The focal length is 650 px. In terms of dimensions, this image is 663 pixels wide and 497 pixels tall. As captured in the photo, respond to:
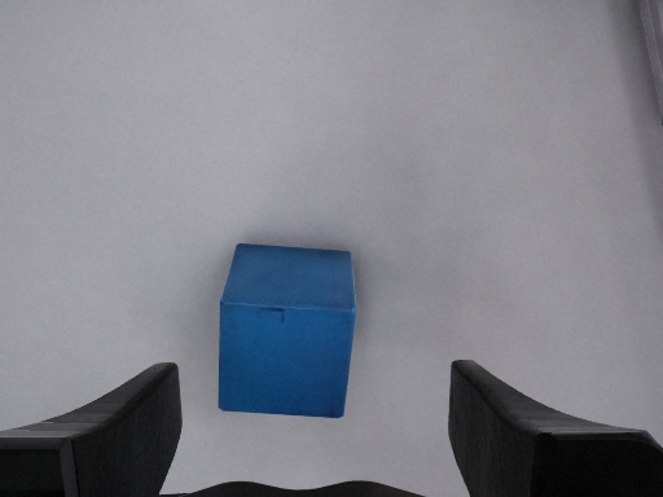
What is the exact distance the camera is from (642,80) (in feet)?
0.807

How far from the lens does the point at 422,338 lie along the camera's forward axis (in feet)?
0.970

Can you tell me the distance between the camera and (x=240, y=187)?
0.265 metres

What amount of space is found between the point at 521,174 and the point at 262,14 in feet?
0.390

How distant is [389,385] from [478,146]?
0.120 m

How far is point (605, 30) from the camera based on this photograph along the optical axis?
23.8 cm

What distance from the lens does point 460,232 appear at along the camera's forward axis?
27.3 centimetres

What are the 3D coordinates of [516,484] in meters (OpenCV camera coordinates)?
(0.035, 0.045, 0.125)

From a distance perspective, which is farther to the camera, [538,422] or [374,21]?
[374,21]

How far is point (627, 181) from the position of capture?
0.864 ft

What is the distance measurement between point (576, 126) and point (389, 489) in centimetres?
20.2

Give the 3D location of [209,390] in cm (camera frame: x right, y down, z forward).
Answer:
(-5.8, 6.8, 30.9)

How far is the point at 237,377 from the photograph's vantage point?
245 mm

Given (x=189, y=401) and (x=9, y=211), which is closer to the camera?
(x=9, y=211)

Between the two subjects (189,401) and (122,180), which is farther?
(189,401)

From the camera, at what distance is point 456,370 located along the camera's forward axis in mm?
172

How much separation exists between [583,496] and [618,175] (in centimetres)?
18.1
